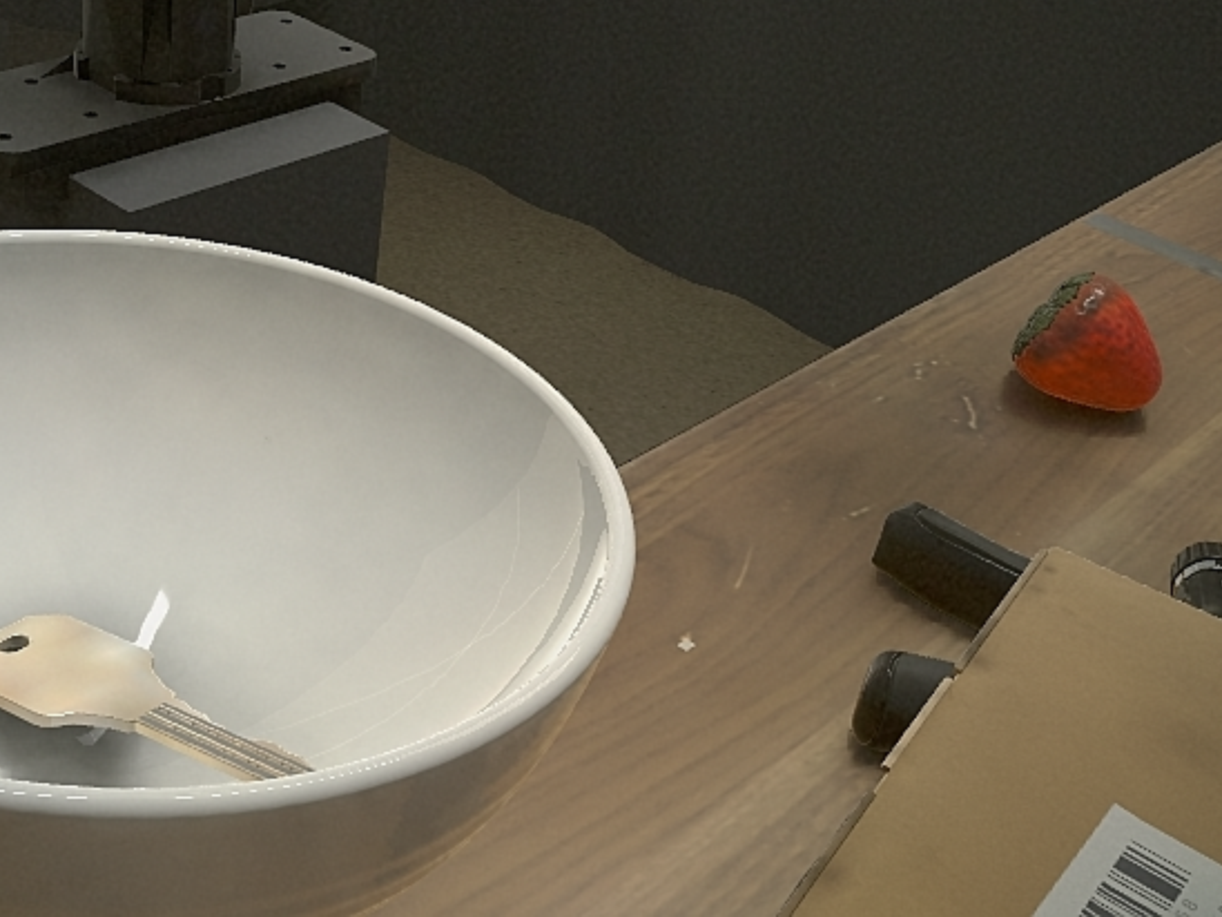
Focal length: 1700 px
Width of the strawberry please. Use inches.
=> 1.9
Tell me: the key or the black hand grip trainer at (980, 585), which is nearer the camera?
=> key
